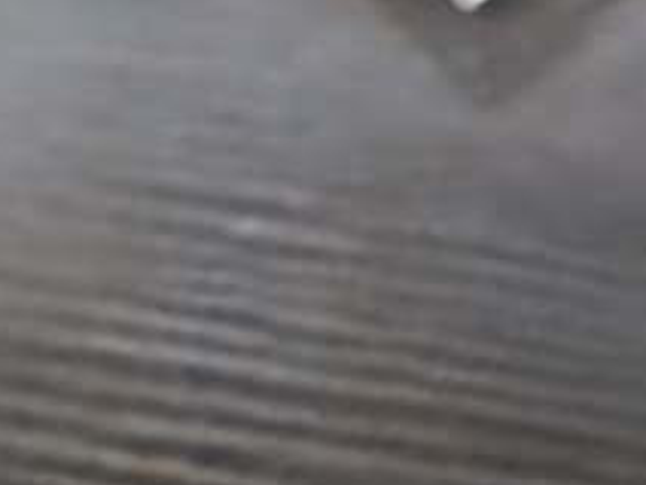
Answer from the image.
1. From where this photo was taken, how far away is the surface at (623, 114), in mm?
Approximately 166 mm.
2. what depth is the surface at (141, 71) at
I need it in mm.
About 164 mm.
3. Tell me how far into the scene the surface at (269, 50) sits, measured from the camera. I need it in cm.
16.4 cm from the camera.
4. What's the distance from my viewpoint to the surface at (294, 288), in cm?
Roughly 16.6 cm.
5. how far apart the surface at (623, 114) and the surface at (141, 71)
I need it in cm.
Close to 6.1 cm.
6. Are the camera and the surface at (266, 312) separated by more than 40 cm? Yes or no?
No
